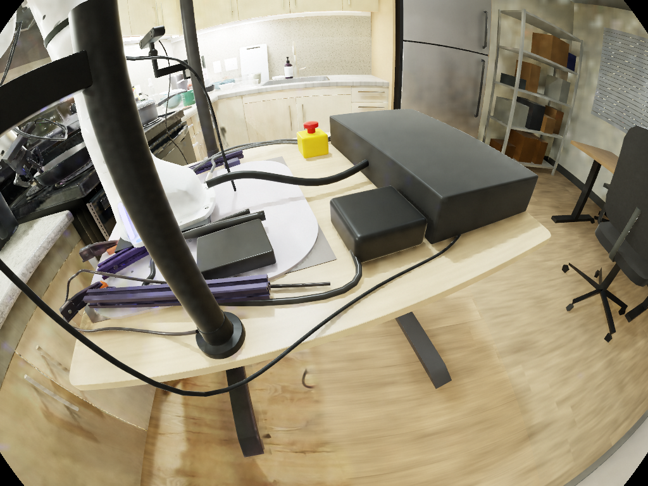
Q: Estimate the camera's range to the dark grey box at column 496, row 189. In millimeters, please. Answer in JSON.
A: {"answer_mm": 373}
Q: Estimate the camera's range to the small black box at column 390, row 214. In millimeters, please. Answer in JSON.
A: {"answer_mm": 382}
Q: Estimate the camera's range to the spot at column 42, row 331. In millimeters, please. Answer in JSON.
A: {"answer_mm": 379}
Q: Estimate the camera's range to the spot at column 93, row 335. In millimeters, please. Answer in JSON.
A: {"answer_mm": 295}
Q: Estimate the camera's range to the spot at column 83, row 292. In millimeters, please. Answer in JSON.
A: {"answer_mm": 319}
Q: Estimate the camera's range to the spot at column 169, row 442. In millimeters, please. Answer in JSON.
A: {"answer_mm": 752}
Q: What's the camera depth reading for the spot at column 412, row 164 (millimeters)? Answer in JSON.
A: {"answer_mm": 425}
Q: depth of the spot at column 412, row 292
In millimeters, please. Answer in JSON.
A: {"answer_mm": 339}
